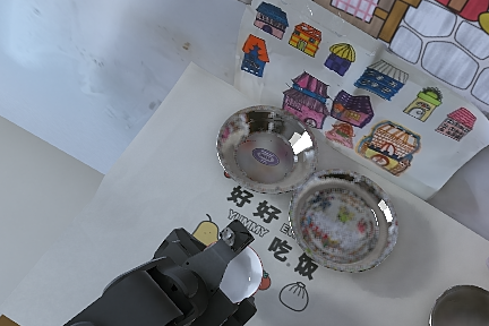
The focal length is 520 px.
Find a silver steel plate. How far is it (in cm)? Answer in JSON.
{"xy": [354, 213], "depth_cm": 77.8}
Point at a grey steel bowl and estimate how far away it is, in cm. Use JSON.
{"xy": [464, 317], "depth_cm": 74.1}
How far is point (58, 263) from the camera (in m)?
0.679
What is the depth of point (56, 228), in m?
1.323
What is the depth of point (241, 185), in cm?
73.3
